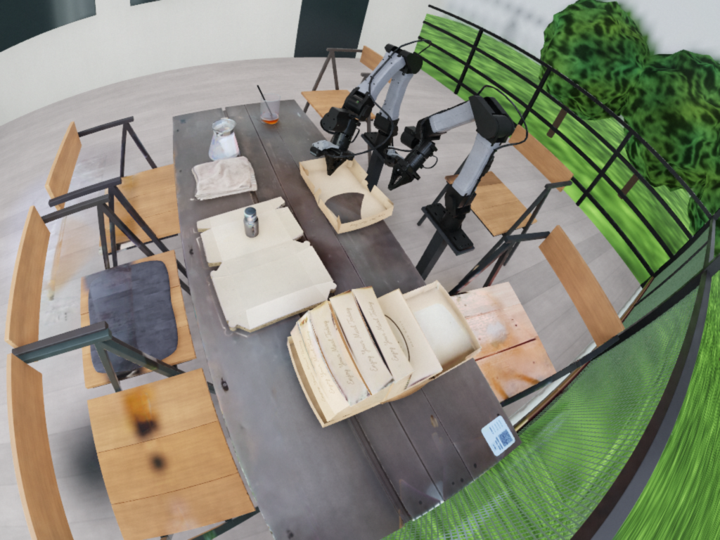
Compute the depth of the wooden chair at pixel 513,377 in camera coordinates. (Unit: mm) Just the number.
1036

Compute the depth of the brown cardboard sheet at pixel 334,184 in camera coordinates. (Unit: mm) Just the number.
1053

Compute the depth of the spot at 155,309 in camera coordinates. (Unit: mm) Just the number.
917

Compute the depth of the spot at 322,183 in camera coordinates. (Unit: mm) Just the number.
1043

